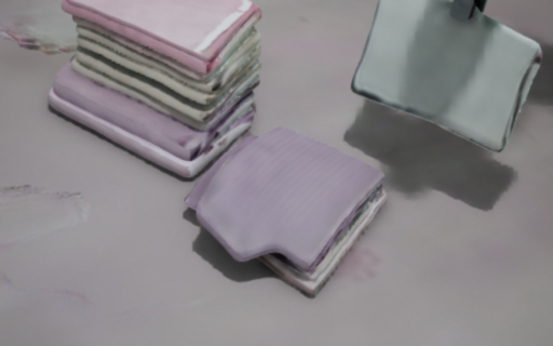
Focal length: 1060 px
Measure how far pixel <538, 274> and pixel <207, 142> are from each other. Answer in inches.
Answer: 14.1 inches
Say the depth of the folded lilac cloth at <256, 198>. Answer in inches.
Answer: 39.7 inches
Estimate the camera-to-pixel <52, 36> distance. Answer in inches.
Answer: 50.2 inches
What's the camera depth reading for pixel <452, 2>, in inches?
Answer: 40.5 inches
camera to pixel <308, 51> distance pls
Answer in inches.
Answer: 50.6 inches
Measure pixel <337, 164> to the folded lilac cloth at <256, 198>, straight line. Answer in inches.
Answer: 3.9 inches
